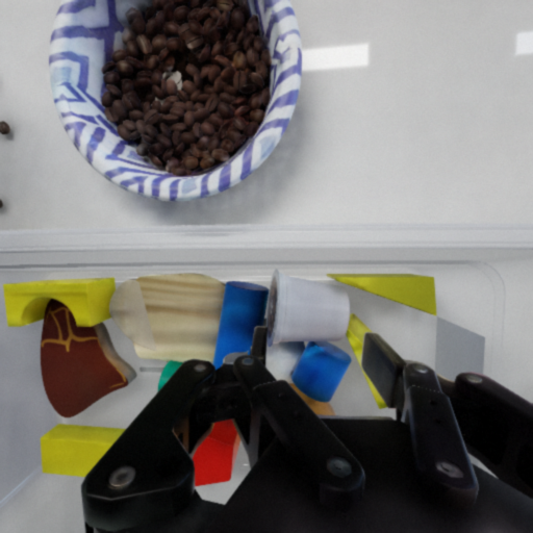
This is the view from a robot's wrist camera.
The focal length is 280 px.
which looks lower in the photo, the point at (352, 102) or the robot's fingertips the robot's fingertips
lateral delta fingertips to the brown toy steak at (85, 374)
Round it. 16 cm left
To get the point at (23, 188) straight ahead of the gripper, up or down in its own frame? up
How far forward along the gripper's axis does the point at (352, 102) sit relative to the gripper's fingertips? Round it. 5 cm
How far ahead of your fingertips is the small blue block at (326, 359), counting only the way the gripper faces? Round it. 1 cm
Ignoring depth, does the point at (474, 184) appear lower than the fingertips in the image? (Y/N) N
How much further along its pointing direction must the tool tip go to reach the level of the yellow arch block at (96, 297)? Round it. 3 cm
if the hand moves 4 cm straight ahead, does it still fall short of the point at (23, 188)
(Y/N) Y
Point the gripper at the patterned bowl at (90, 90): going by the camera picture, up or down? up
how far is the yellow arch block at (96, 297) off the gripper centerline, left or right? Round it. 14 cm left
